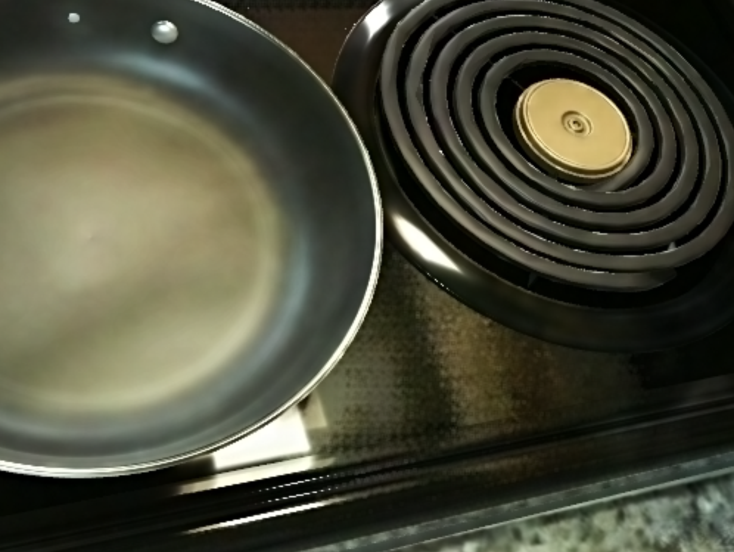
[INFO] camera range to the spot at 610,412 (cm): 41.6
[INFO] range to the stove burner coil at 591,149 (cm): 47.1
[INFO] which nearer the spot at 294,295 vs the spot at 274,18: spot at 294,295
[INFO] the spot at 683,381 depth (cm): 43.4
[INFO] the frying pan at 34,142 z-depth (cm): 38.0
